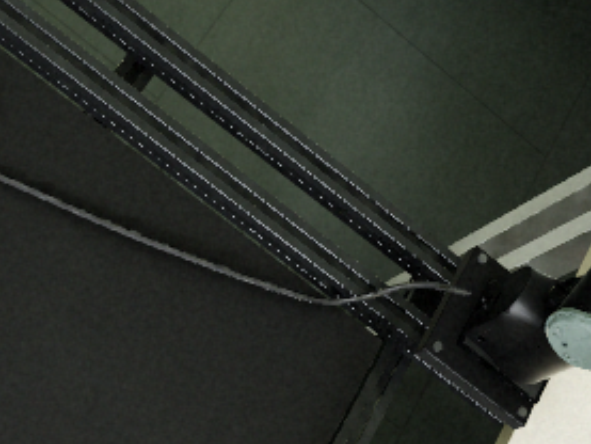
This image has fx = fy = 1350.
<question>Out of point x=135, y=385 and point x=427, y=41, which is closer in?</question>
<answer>point x=135, y=385</answer>
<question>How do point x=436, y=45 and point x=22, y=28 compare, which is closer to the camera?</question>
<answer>point x=22, y=28</answer>
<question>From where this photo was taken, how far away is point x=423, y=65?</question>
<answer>2.32 metres</answer>
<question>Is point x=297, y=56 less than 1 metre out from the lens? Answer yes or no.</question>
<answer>no</answer>
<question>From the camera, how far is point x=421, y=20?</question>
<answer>2.35 metres</answer>
